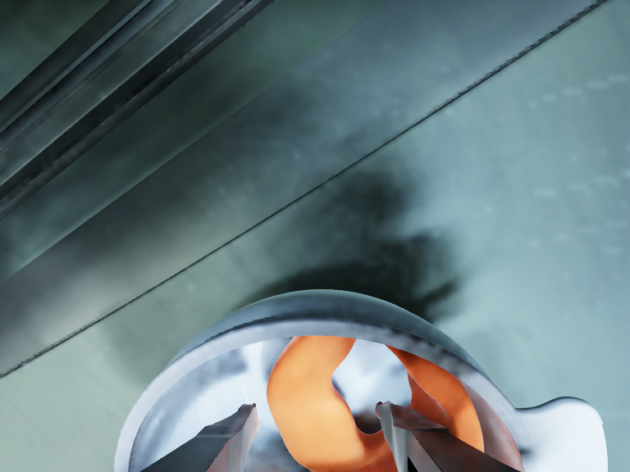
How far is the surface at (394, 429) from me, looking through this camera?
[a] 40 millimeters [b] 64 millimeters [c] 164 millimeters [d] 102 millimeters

[d]

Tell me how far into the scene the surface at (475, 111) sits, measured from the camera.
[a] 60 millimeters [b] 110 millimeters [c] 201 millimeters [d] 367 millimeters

[b]

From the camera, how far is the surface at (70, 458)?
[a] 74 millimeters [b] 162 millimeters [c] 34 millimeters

[b]

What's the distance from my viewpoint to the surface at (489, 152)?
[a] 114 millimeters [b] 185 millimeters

[a]

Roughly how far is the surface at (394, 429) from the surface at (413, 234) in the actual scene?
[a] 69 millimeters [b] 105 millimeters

[a]

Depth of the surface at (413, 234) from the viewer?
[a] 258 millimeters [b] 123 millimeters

[b]

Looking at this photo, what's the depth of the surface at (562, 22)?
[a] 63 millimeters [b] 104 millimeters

[b]

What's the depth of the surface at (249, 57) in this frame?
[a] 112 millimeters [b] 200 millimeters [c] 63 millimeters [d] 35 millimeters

[a]

